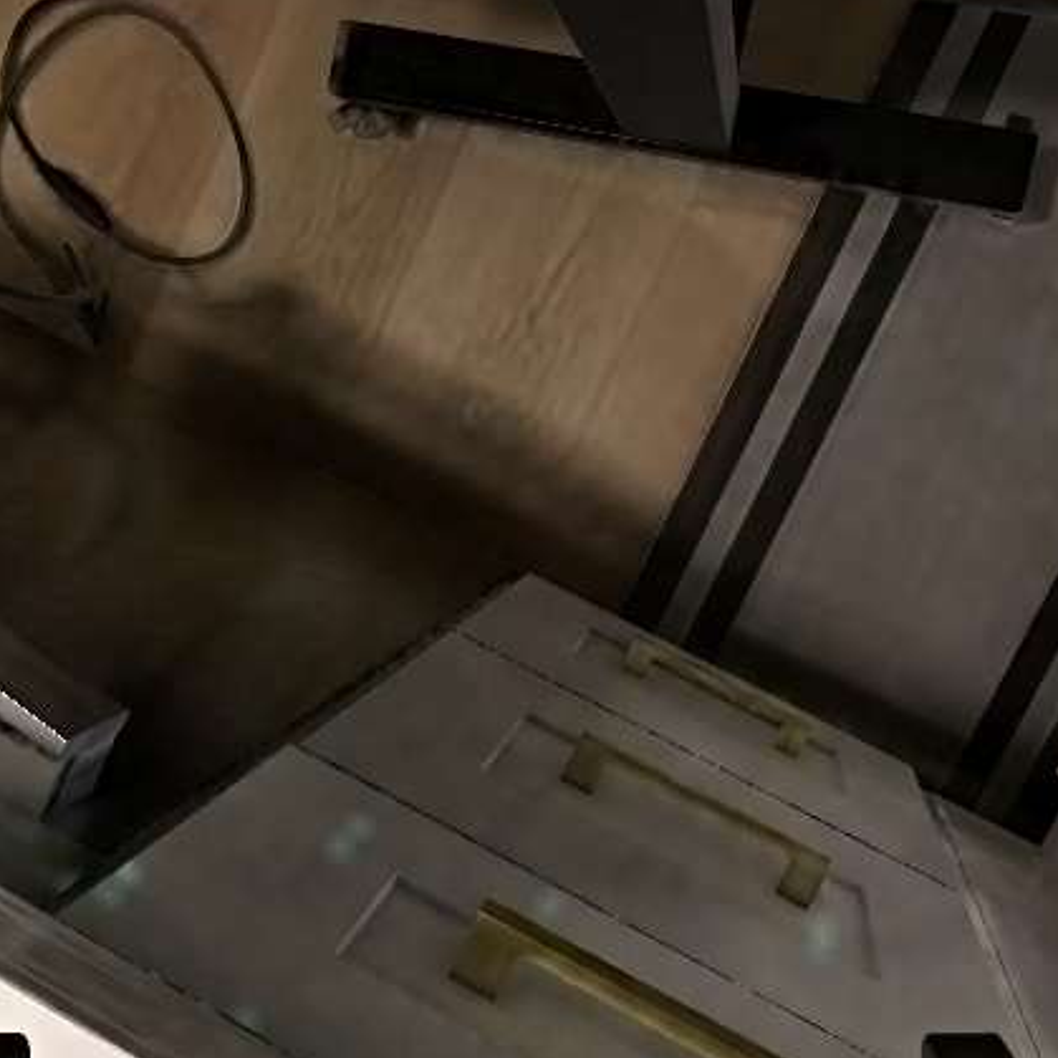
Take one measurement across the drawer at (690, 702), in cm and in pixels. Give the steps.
Real size: about 36.4 cm
Endpoints: (492, 600), (936, 830)
Size in pixels = sqrt((936 - 492)^2 + (830 - 600)^2) = 500 px
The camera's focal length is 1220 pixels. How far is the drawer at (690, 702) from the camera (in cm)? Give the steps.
Depth = focal length * real size / size in pixels = 1220 * 36.4 / 500 = 88.8 cm
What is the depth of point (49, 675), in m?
0.428
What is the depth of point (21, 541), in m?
0.637
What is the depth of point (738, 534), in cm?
116.8
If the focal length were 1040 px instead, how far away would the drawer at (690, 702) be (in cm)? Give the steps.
Depth = focal length * real size / size in pixels = 1040 * 36.4 / 500 = 75.7 cm
